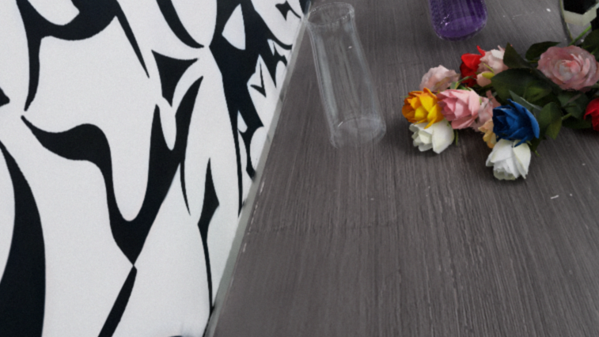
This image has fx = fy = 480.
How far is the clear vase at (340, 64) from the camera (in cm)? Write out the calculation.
Actual span: about 20.8 cm
Edges: (325, 3), (361, 149)
Apparent span = sqrt((361 - 325)^2 + (149 - 3)^2) = 150 px
Depth = focal length * actual span / apparent span = 480 * 20.8 / 150 = 66.6 cm
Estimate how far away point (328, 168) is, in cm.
67.0
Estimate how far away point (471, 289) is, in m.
0.471
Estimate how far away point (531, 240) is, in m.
0.503
